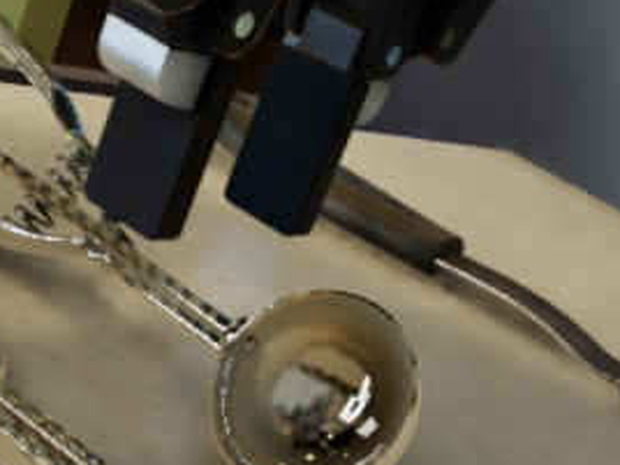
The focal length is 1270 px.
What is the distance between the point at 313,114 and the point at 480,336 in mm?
141

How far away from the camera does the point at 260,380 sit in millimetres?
260

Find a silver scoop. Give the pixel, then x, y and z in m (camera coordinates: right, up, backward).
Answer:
[292,392], at (-0.004, -0.033, -0.263)

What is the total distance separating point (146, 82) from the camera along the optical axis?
223 millimetres

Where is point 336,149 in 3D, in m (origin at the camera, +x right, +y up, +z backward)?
(0.006, 0.018, -0.270)

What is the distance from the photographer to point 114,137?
9.53 inches

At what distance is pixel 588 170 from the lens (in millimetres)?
699

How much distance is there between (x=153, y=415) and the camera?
0.26 metres

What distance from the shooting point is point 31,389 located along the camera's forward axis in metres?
0.25

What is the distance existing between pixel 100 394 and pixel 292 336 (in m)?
0.04

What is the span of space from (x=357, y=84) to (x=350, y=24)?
0.50 inches

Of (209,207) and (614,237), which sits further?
(614,237)

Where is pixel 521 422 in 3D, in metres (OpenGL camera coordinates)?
(0.056, -0.050, -0.332)

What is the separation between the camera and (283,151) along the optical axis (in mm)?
274

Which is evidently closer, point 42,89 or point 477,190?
point 42,89

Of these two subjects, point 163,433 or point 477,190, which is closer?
point 163,433

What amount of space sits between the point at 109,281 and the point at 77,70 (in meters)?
0.43

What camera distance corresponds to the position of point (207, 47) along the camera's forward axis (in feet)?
0.74
